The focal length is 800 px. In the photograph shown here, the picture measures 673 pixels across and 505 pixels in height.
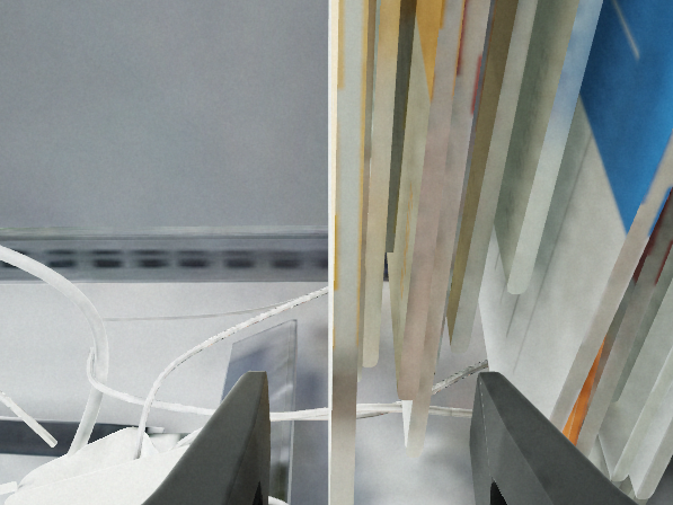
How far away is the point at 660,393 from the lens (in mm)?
179

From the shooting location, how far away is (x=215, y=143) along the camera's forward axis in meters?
0.41

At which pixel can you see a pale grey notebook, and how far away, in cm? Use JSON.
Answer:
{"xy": [667, 435], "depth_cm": 18.0}

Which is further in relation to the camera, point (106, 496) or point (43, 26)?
point (43, 26)

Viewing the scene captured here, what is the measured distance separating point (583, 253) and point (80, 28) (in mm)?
315

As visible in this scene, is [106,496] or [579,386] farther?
[106,496]

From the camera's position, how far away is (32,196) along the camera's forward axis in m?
0.42

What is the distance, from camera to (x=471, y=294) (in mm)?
183

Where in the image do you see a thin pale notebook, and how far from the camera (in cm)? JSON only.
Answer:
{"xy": [344, 229], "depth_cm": 9.0}

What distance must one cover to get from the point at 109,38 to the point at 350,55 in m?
0.34

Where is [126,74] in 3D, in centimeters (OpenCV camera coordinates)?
(-10.4, -8.8, 39.4)

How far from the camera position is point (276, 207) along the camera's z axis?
0.42 meters

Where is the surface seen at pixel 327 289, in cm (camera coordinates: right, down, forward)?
(-0.5, 1.9, 40.7)

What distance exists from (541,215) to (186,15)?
0.28 meters

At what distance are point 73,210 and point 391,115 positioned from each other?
318 mm

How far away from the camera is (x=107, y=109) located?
1.316 ft

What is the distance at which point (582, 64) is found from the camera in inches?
5.10

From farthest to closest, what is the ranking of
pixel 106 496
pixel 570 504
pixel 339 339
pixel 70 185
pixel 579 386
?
pixel 70 185 → pixel 106 496 → pixel 579 386 → pixel 339 339 → pixel 570 504

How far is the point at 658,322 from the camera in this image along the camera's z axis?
174mm
